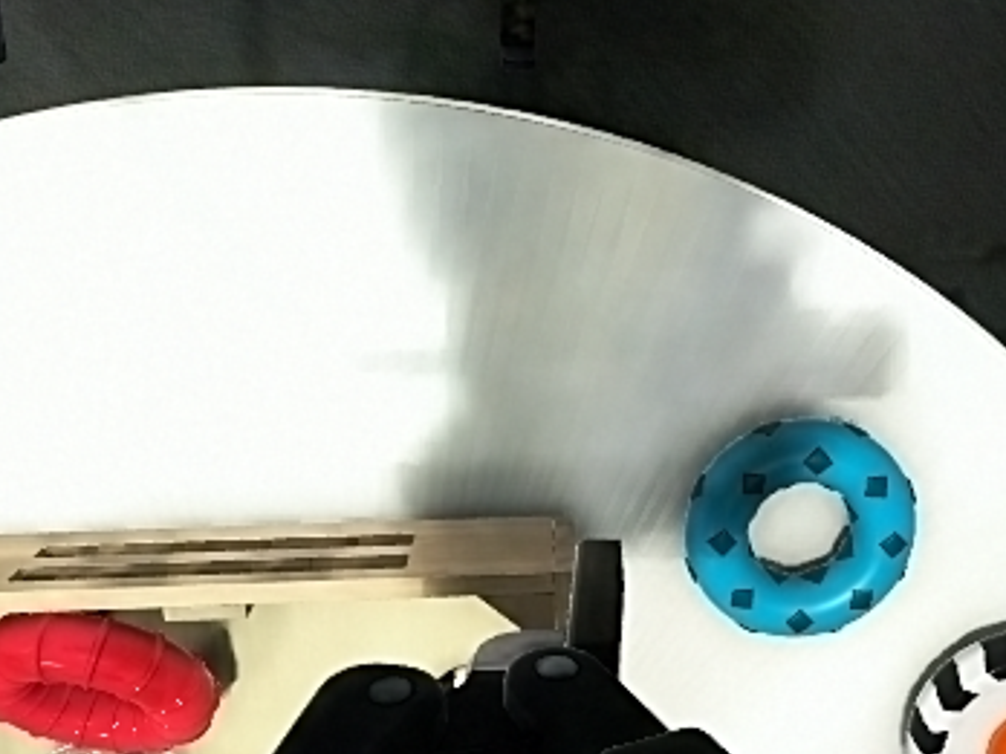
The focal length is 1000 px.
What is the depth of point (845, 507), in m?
0.434
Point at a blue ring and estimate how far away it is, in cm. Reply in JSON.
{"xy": [727, 564], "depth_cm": 40.5}
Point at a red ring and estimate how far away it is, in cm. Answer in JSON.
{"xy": [93, 663], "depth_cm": 35.7}
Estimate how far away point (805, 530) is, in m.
0.436
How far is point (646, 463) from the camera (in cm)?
42.2
